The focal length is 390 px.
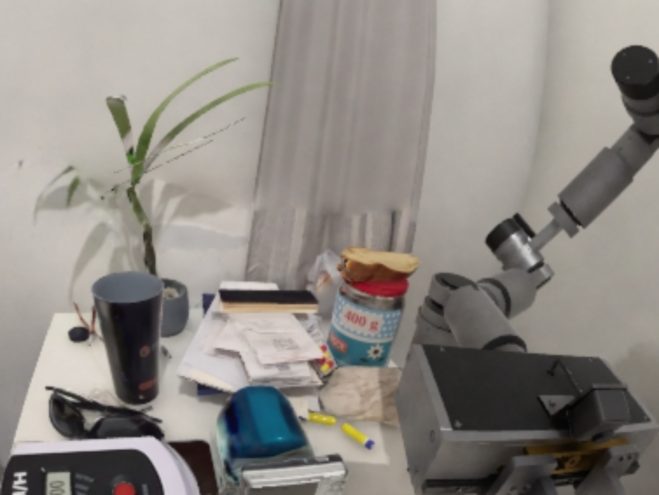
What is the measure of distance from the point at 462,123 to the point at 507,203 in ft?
0.889

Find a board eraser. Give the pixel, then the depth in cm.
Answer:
(299, 301), 53.7 cm

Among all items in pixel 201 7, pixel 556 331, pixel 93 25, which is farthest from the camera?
pixel 556 331

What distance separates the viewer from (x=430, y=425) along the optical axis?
16.4 centimetres

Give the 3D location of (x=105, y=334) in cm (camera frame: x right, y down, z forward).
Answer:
(-22.4, 8.6, 33.7)

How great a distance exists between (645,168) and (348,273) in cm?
73.0

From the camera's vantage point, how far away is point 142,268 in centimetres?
58.6

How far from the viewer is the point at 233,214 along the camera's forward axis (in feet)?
2.071

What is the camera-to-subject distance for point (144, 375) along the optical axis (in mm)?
364

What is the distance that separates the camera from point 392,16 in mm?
524

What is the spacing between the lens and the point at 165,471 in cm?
24.2

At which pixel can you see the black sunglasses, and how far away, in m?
[74,429], 0.299 m

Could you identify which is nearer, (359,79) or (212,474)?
(212,474)

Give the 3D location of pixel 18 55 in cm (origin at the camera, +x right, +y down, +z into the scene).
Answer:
(-44.2, -30.4, 39.2)

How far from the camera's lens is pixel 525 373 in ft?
0.665

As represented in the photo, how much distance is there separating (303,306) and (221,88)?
359mm

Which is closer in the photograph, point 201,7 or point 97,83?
point 97,83

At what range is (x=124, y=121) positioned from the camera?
1.182ft

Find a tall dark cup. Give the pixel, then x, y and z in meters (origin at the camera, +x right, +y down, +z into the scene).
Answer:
[131,333], at (-0.192, 0.082, 0.337)

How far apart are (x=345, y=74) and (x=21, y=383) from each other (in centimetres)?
79.4
